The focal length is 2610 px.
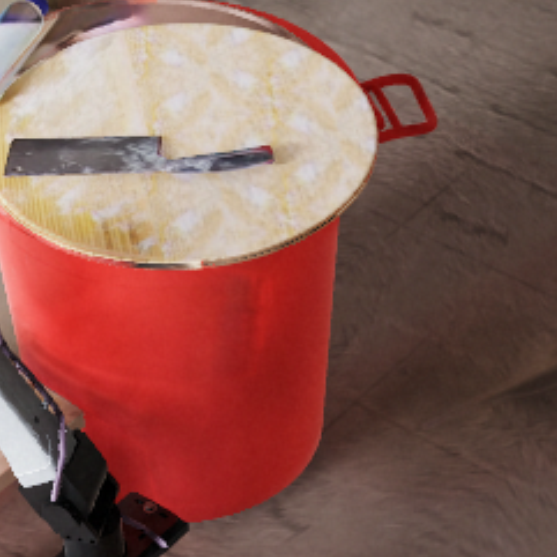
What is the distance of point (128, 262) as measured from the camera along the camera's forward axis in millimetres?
2800

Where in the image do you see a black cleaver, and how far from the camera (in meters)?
(119, 156), 2.929 meters

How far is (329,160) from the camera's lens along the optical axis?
9.590 feet

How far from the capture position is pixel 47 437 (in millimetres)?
2667

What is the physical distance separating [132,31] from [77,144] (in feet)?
0.766

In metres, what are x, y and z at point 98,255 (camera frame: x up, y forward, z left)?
(0.025, 2.807, 0.194)

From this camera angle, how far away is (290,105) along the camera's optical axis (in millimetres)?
3004

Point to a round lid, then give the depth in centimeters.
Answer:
[225, 65], 306.7 centimeters

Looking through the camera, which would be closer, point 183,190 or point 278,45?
point 183,190

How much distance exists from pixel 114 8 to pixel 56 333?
0.426m

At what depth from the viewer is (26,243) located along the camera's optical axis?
2976 millimetres

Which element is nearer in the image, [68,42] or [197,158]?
[197,158]

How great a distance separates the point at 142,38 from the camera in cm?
311.3

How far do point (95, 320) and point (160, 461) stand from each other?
0.235 metres

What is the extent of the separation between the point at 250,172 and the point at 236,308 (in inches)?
6.68

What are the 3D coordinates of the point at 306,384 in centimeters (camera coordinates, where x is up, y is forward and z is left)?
(-12.9, 317.1, -3.4)

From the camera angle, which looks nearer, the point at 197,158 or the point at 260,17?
the point at 197,158

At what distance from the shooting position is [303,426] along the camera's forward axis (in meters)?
3.221

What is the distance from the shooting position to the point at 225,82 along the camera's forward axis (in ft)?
9.979
